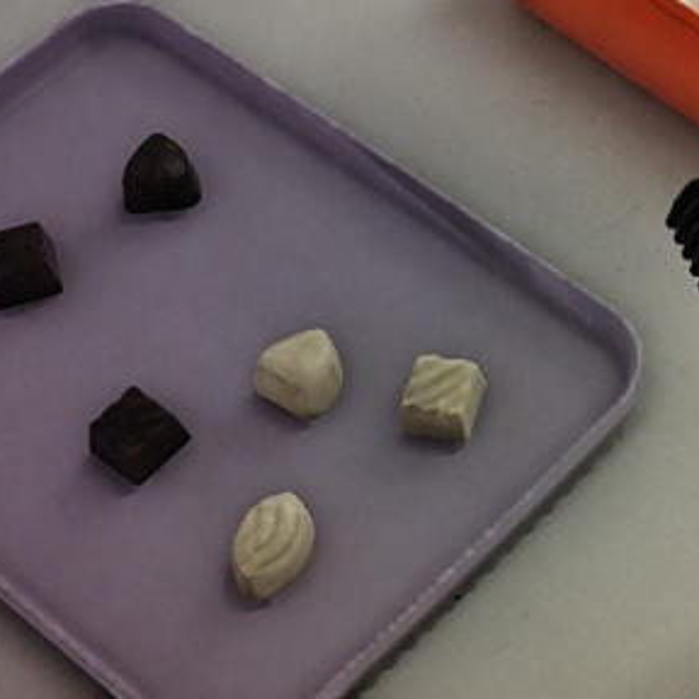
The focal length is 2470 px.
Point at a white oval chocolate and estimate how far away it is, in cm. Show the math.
Position in the image: (277, 520)
Edge pixels: (235, 582), (305, 512)
Apparent size = sqrt((305 - 235)**2 + (582 - 512)**2) = 99 px
Real size ~ 3.4 cm
Distance from the camera = focal length * real size / apparent size = 2470 * 3.4 / 99 = 84.8 cm
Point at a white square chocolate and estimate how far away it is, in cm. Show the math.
Position in the image: (430, 404)
Edge pixels: (436, 436), (449, 359)
Apparent size = sqrt((449 - 436)**2 + (436 - 359)**2) = 78 px
Real size ~ 2.8 cm
Distance from the camera = focal length * real size / apparent size = 2470 * 2.8 / 78 = 88.7 cm
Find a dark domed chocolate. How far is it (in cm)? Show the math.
Position in the image: (146, 190)
Edge pixels: (156, 133), (163, 211)
Apparent size = sqrt((163 - 156)**2 + (211 - 133)**2) = 78 px
Real size ~ 3.0 cm
Distance from the camera = focal length * real size / apparent size = 2470 * 3.0 / 78 = 95.0 cm
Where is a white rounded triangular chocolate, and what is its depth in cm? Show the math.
Position in the image: (285, 379)
Edge pixels: (281, 406), (324, 330)
Apparent size = sqrt((324 - 281)**2 + (406 - 330)**2) = 87 px
Real size ~ 3.1 cm
Distance from the camera = focal length * real size / apparent size = 2470 * 3.1 / 87 = 88.0 cm
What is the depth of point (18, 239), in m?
0.930
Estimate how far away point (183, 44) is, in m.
0.996
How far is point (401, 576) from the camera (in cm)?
84.4
